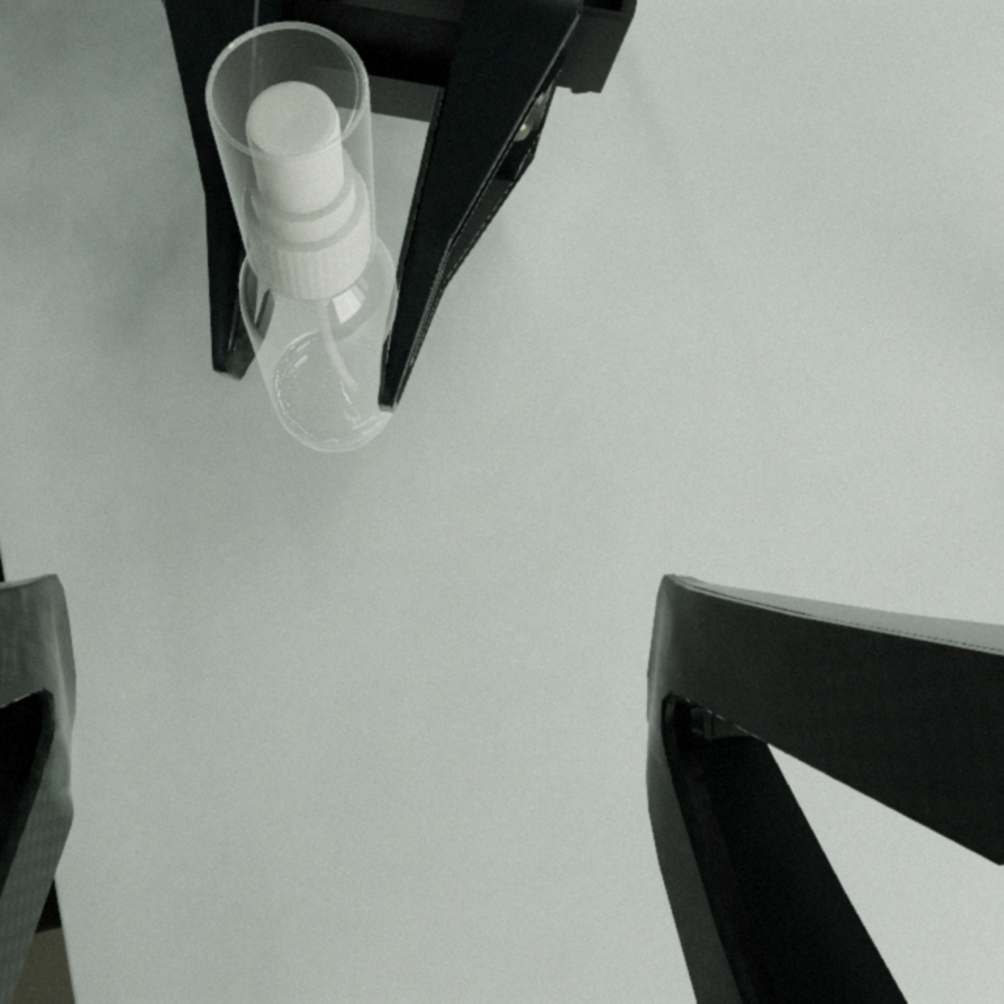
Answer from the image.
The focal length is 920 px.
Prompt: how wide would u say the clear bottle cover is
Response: 0.022m

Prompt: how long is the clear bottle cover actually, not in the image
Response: 0.045m

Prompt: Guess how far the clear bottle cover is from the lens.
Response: 0.139m

